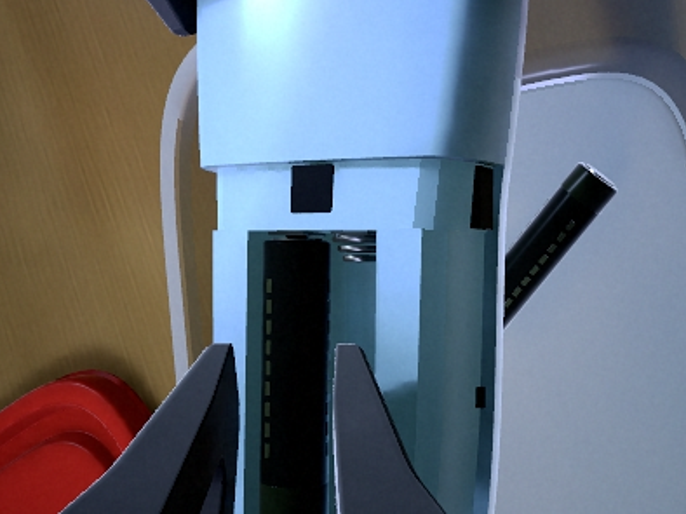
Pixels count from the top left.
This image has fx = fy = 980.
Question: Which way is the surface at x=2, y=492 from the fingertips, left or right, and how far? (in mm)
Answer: left: 92

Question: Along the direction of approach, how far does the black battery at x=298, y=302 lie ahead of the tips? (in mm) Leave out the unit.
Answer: 13

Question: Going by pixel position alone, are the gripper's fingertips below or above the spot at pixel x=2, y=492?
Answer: above

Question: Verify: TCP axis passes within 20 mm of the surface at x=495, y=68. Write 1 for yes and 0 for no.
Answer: 0

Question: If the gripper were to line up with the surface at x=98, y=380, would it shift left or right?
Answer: left

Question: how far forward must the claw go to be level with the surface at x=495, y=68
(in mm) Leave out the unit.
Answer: 30

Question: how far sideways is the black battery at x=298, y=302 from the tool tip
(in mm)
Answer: right: 1

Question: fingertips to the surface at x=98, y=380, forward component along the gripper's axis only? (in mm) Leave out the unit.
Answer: 93

